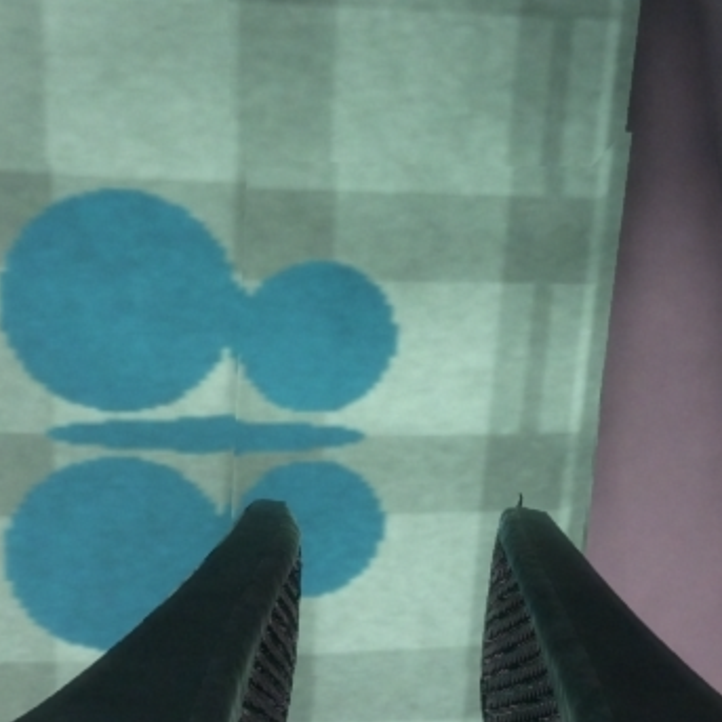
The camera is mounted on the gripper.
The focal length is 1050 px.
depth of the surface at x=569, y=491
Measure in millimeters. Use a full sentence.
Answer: From the lens, the surface at x=569, y=491 is about 180 millimeters away.
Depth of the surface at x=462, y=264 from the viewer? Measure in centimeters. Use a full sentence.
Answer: The range from the camera to the surface at x=462, y=264 is 16.3 centimeters.
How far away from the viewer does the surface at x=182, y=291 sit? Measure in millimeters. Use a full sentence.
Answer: Relative to the camera, the surface at x=182, y=291 sits at a depth of 156 millimeters.
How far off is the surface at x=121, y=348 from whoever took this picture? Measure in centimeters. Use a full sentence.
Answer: In this image, the depth of the surface at x=121, y=348 is roughly 15.8 centimeters.
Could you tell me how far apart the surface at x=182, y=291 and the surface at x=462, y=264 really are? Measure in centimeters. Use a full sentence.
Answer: As the crow flies, the surface at x=182, y=291 to the surface at x=462, y=264 is 4.3 centimeters.
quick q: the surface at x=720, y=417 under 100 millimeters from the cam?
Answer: No
